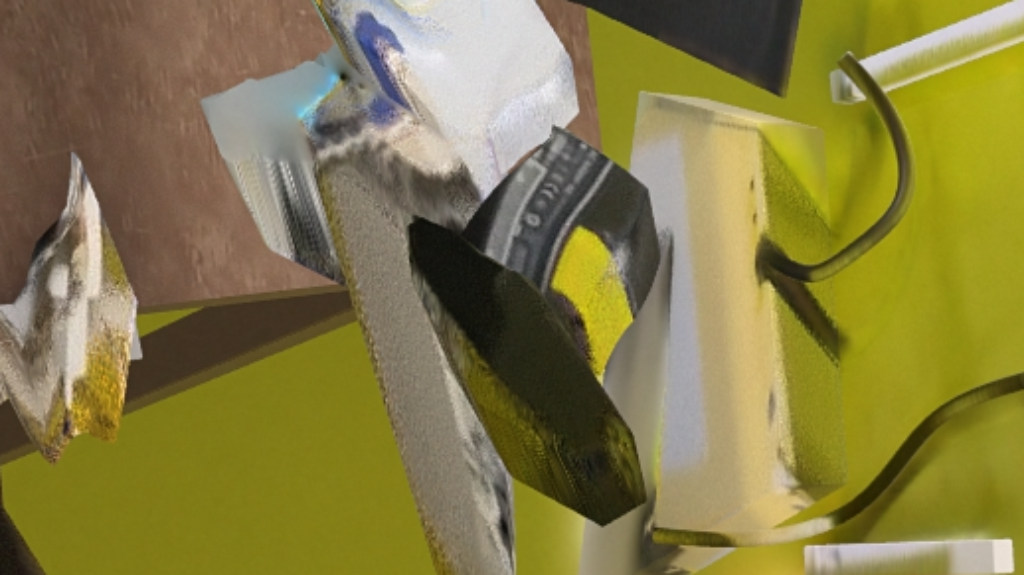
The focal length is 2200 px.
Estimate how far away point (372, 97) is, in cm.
87.2
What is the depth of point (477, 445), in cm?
92.1
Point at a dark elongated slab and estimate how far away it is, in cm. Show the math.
Position in the image: (471, 303)
Edge pixels: (417, 215), (614, 521)
Size in pixels = √((614 - 417)² + (521 - 215)²) = 364 px
Actual size ≈ 15.2 cm
Depth = focal length · actual size / size in pixels = 2200 · 15.2 / 364 = 91.9 cm
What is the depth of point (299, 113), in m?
0.851
